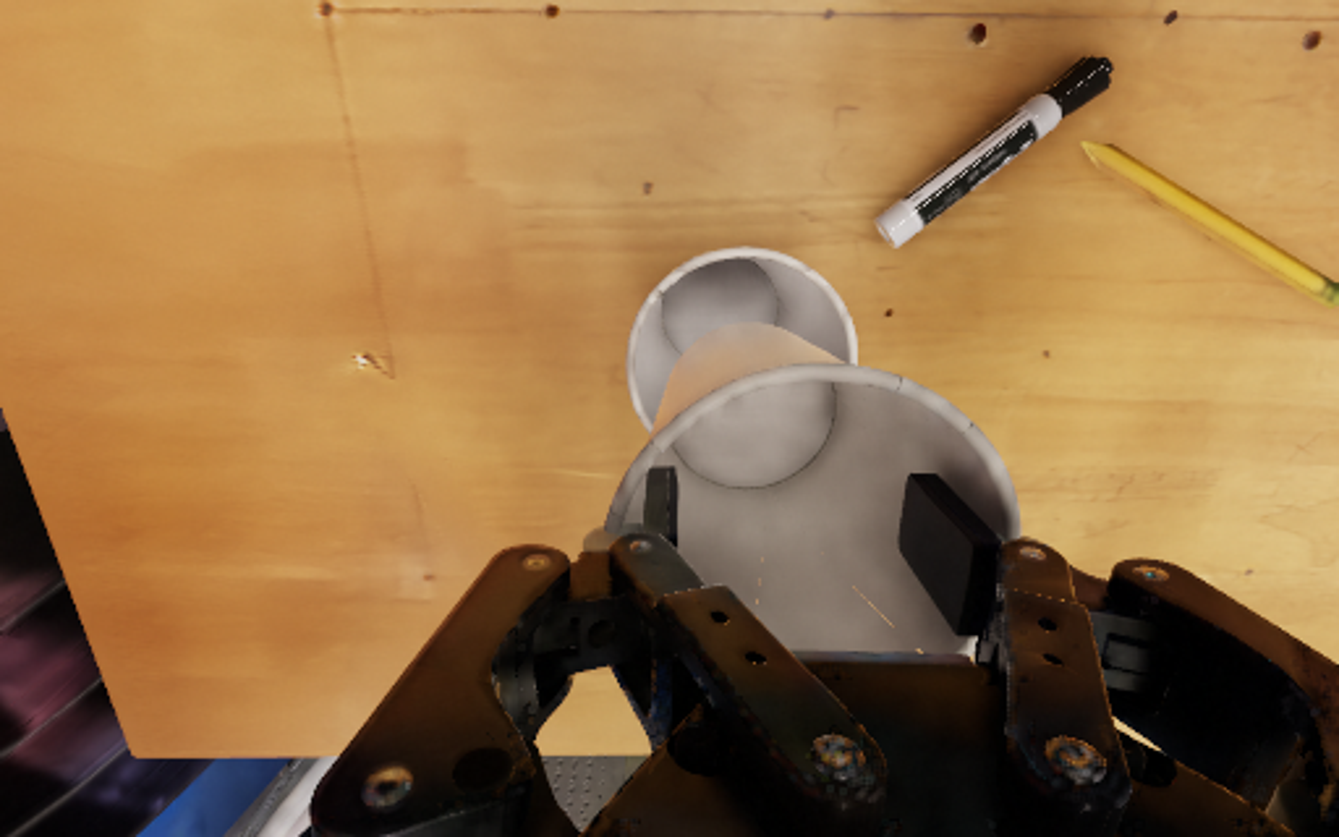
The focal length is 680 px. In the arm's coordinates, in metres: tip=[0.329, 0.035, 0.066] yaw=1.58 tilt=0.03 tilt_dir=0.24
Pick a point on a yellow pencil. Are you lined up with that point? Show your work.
Yellow pencil: at (1267, 249)
Spot straight below the gripper: (750, 404)
Error right in the image ≈ 0.280 m
Error up in the image ≈ 0.044 m
Image right, in the arm's axes = (cos(yaw), sin(yaw)) = (cos(1.58), sin(1.58)) = (-0.009, 1.000)
Image up, in the arm's axes = (-sin(yaw), cos(yaw)) = (-1.000, -0.009)
Move = error right × image right + error up × image up = 0.280 × (-0.009, 1.000) + 0.044 × (-1.000, -0.009) = (-0.047, 0.280) m
Goal = tip + move = (0.329, 0.035) + (-0.047, 0.280) = (0.282, 0.315) m
Length of the move = √((-0.047)² + 0.280²) = 0.284 m
Lined up (within 0.02 m)? 0.284 ≥ 0.02, so no
